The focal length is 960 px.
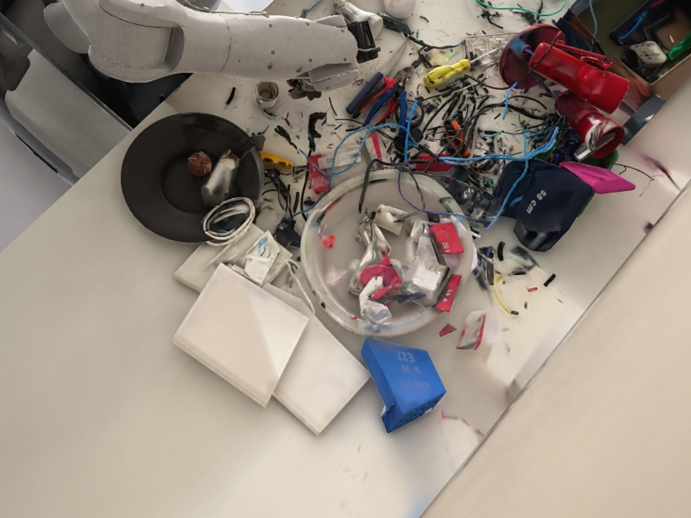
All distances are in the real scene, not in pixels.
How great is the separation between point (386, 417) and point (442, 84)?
0.643m

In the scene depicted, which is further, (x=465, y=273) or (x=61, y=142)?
(x=61, y=142)

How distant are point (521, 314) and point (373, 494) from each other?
408 millimetres

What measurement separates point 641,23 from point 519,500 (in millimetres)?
1167

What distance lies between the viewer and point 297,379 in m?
1.558

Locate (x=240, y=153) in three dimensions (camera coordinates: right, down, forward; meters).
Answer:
(-0.183, -0.184, 1.656)

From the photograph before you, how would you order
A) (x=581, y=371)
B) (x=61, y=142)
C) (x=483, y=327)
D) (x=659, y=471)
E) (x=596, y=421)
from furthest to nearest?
(x=61, y=142)
(x=483, y=327)
(x=581, y=371)
(x=596, y=421)
(x=659, y=471)

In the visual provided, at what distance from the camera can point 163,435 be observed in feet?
5.047

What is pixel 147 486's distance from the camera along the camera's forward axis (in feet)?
4.959

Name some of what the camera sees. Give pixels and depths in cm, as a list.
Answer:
- blue carton (396, 384): 152.0 cm
- yellow screwdriver (440, 74): 177.5 cm
- red lamp fixture (581, 76): 170.6 cm
- thick white box (247, 355): 152.0 cm

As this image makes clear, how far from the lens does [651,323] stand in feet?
3.776

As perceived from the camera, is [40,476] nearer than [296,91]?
Yes

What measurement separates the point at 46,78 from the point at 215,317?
110.1 cm

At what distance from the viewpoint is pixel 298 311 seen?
1.592m

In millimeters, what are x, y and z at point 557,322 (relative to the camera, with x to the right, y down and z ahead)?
(373, 112, 1690)

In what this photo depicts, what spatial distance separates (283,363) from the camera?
1524 millimetres

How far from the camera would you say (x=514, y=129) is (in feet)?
5.886

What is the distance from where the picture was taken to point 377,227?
5.425ft
